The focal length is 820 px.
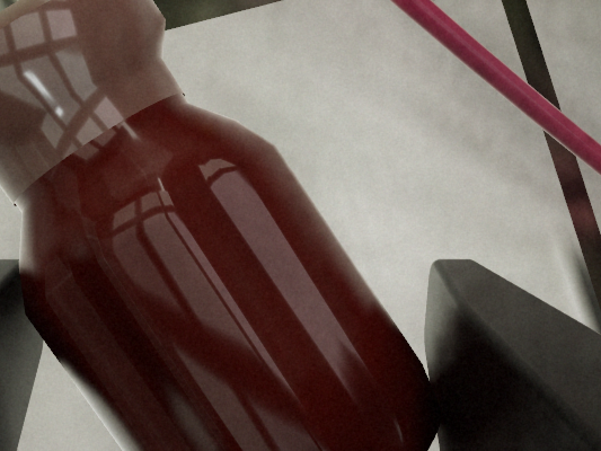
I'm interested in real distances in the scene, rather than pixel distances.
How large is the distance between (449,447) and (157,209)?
3.4 centimetres

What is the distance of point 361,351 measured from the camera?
0.232 ft

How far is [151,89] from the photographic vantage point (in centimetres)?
7.2

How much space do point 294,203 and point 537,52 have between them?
0.102 metres

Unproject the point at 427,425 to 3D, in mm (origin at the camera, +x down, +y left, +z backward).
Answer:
(18, -11, -74)

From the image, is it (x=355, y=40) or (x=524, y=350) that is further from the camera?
(x=355, y=40)

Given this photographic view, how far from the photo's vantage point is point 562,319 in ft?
0.217

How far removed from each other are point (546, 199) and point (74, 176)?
110mm

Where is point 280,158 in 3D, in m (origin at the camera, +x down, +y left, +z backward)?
(-0.006, 0.002, -0.075)

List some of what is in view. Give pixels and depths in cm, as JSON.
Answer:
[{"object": "pink wire basket", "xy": [600, 158], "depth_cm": 12.9}]

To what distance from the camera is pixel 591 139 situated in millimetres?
128

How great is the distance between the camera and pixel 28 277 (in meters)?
0.071

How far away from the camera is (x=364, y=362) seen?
7.1 cm

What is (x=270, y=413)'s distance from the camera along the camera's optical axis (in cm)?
6.6

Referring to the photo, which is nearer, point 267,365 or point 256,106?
point 267,365

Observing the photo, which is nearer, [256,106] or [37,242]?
[37,242]

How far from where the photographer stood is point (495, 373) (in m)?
0.062

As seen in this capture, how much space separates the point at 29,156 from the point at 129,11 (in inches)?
0.60
